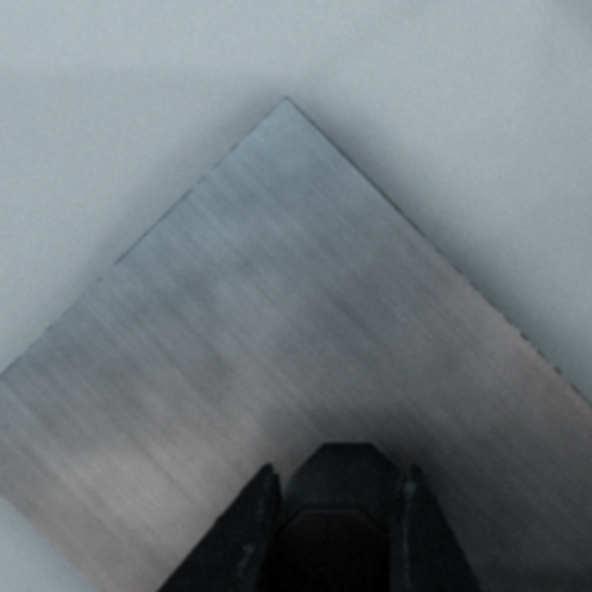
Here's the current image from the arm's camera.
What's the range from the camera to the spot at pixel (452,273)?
108 millimeters
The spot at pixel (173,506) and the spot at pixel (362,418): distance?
36 millimeters
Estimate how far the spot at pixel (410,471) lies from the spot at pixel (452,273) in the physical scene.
33 millimeters
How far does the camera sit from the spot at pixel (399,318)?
111 millimeters
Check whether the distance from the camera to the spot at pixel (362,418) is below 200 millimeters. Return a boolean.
true
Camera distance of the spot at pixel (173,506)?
123 millimeters
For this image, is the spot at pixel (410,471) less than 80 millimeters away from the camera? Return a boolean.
false
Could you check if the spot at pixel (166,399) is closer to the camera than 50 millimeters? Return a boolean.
false
